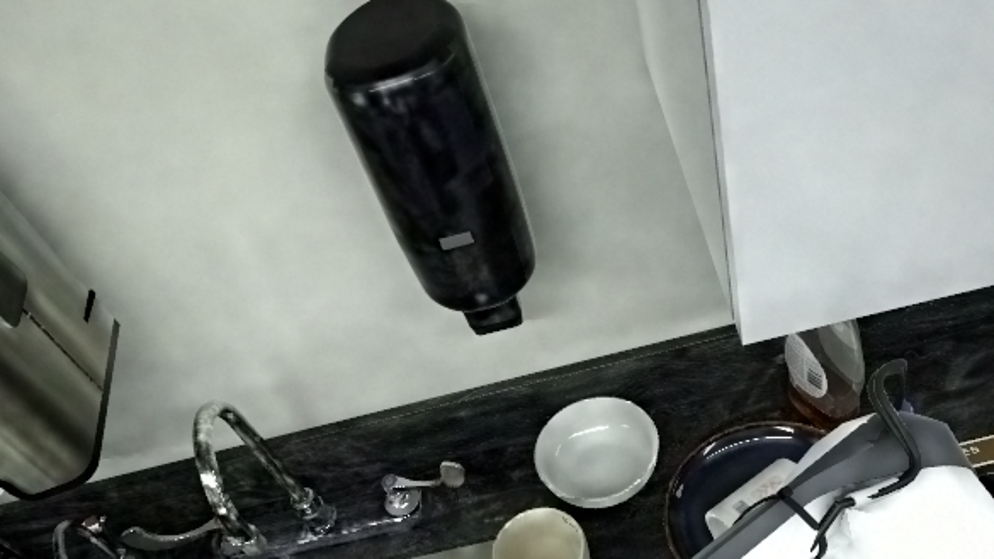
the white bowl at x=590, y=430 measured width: 142 mm
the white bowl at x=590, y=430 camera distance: 1079 mm
